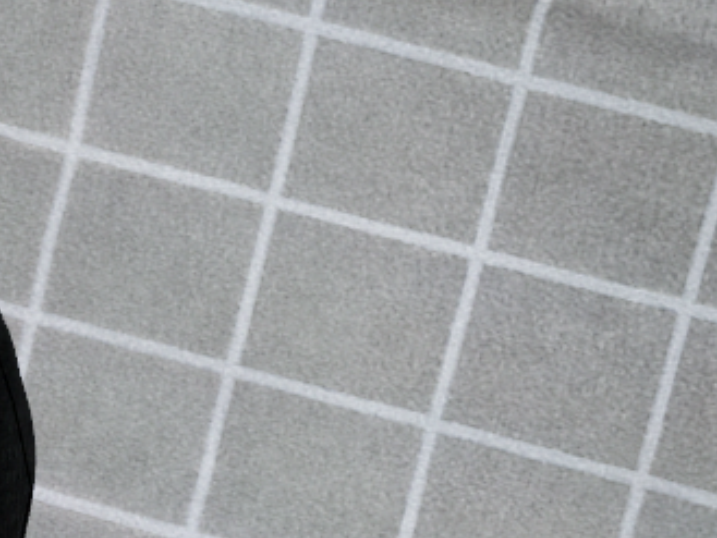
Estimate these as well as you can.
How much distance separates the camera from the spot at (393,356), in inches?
12.4

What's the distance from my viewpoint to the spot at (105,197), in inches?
12.7

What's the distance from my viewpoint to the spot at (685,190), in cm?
30.4

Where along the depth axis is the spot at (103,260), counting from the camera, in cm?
32.3

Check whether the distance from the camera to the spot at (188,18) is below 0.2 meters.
no

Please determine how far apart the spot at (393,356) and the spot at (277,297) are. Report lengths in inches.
1.1

